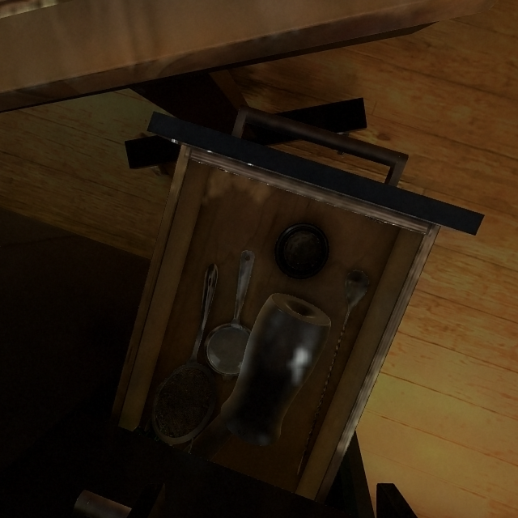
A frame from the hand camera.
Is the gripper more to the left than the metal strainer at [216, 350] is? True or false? false
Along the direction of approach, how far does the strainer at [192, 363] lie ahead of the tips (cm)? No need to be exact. 30
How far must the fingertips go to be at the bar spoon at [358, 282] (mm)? 314
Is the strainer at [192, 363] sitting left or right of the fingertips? left
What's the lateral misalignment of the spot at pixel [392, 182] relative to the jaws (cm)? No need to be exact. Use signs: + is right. 12
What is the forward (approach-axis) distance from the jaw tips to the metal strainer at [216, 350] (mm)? 291
